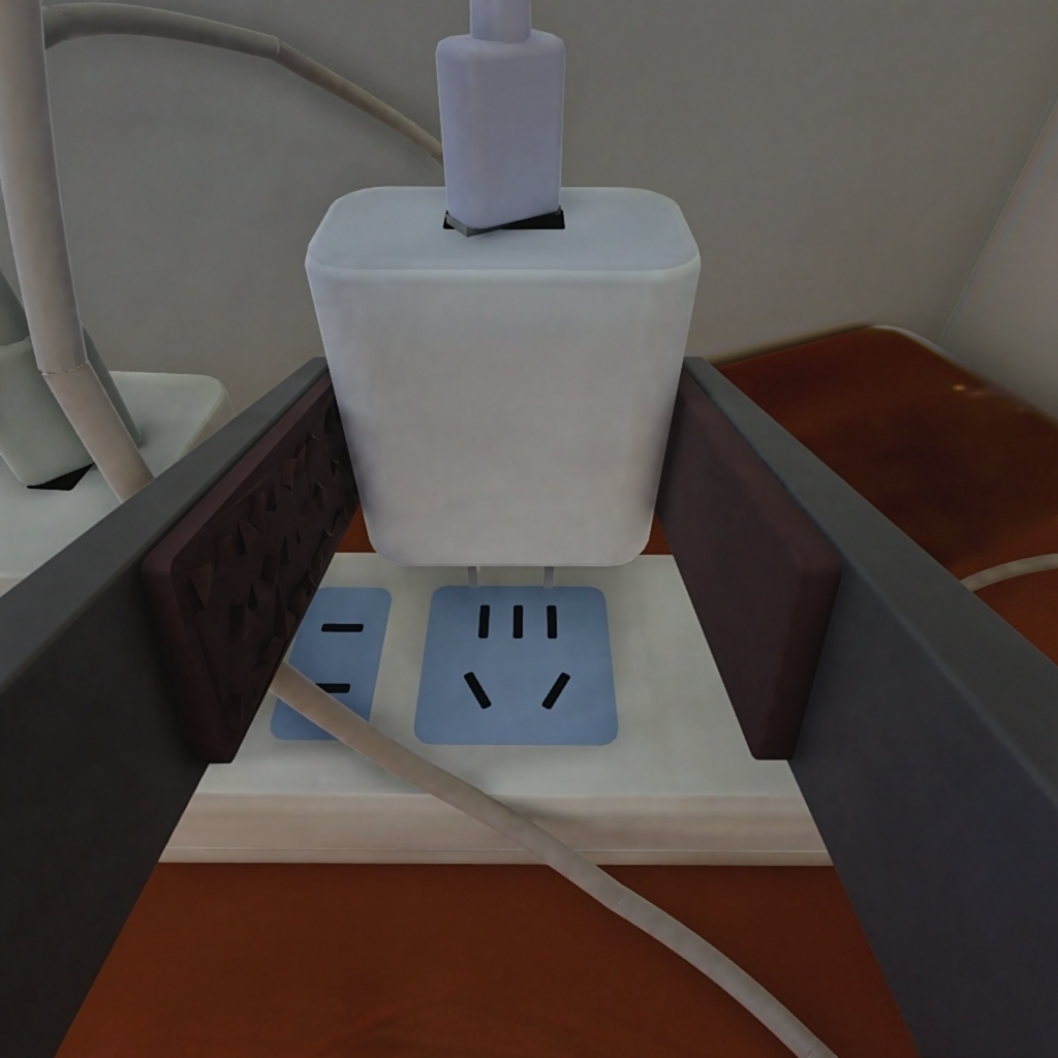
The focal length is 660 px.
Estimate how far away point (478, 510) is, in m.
0.087
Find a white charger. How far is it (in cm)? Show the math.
Location: (481, 341)
Edges: (333, 386), (677, 388)
Apparent span = sqrt((677 - 333)^2 + (388 - 386)^2) = 344 px
True span: about 3.9 cm
Depth = focal length * true span / apparent span = 660 * 3.9 / 344 = 7.5 cm
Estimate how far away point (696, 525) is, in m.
0.072
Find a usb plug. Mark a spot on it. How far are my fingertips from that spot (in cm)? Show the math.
Where the fingertips would meet: pixel (508, 428), depth: about 9.7 cm
Usb plug: pixel (488, 70), depth: about 6.0 cm
Ahead = object depth - fingertip depth = 6.0 - 9.7 = -3.7 cm
Right of the fingertips: about -0.1 cm
Down from the fingertips: about -2.6 cm
Straight-line distance = sqrt(ahead^2 + right^2 + down^2) = sqrt((-3.7)^2 + (-0.1)^2 + (-2.6)^2) = 4.5 cm
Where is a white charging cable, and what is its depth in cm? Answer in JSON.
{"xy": [55, 301], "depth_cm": 5.8}
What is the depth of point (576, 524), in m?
0.089
